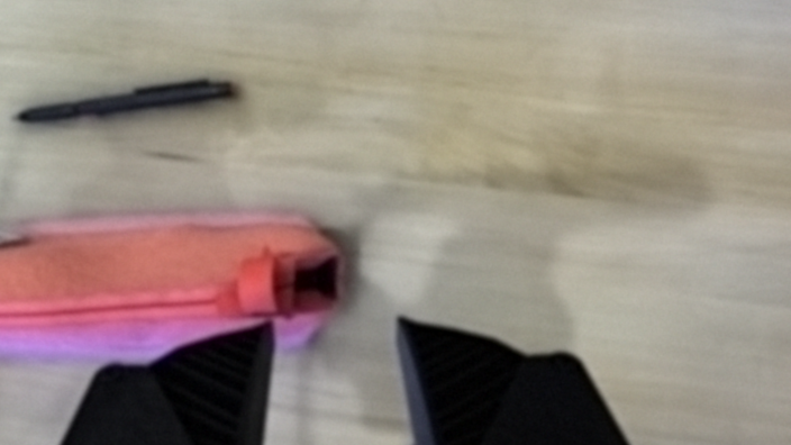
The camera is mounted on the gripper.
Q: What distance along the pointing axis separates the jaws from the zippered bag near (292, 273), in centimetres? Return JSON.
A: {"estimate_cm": 5.7}
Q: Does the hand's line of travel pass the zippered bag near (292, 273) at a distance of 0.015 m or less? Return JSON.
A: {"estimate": false}
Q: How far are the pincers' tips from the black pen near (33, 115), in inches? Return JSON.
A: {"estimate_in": 9.8}
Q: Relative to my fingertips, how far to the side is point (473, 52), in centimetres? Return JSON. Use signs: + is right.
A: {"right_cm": 8.1}
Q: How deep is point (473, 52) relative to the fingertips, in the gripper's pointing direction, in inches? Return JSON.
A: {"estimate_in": 6.9}
